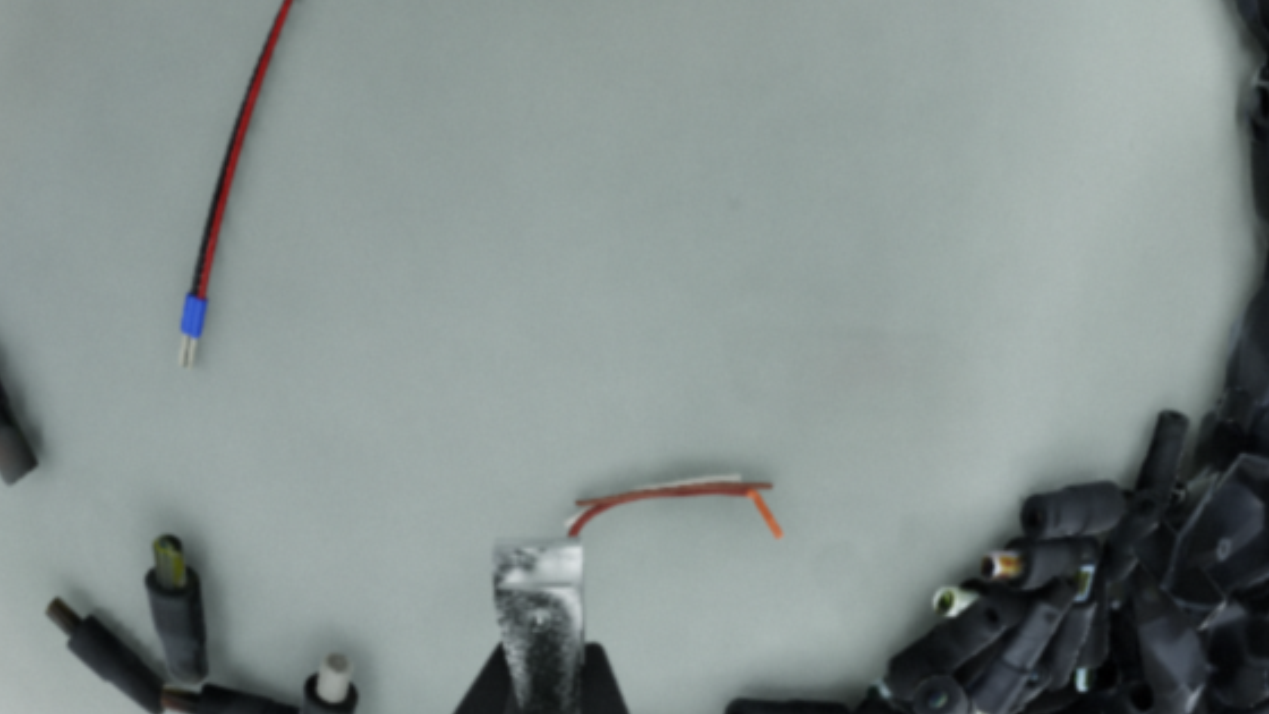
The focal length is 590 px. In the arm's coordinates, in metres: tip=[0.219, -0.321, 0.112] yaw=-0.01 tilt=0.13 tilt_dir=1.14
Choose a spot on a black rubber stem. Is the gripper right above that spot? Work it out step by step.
Black rubber stem: pixel (139, 685)
Going straight down, the gripper lands at: (551, 497)
Error right in the image ≈ -0.151 m
Error up in the image ≈ -0.081 m
Image right, in the arm's axes = (cos(yaw), sin(yaw)) = (cos(-0.01), sin(-0.01)) = (1.000, -0.010)
Image up, in the arm's axes = (-sin(yaw), cos(yaw)) = (0.010, 1.000)
Move = error right × image right + error up × image up = -0.151 × (1.000, -0.010) + (-0.081) × (0.010, 1.000) = (-0.152, -0.079) m
Goal = tip + move = (0.219, -0.321) + (-0.152, -0.079) = (0.067, -0.400) m
Length of the move = √((-0.152)² + (-0.079)²) = 0.171 m
Lined up (within 0.02 m)? 0.171 ≥ 0.02, so no
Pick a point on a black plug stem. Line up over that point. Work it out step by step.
Black plug stem: pixel (329, 687)
Going straight down, the gripper lands at: (551, 497)
Error right in the image ≈ -0.066 m
Error up in the image ≈ -0.060 m
Image right, in the arm's axes = (cos(yaw), sin(yaw)) = (cos(-0.01), sin(-0.01)) = (1.000, -0.010)
Image up, in the arm's axes = (-sin(yaw), cos(yaw)) = (0.010, 1.000)
Move = error right × image right + error up × image up = -0.066 × (1.000, -0.010) + (-0.060) × (0.010, 1.000) = (-0.067, -0.059) m
Goal = tip + move = (0.219, -0.321) + (-0.067, -0.059) = (0.152, -0.380) m
Length of the move = √((-0.067)² + (-0.059)²) = 0.089 m
Lined up already (within 0.02 m)? 0.089 ≥ 0.02, so no
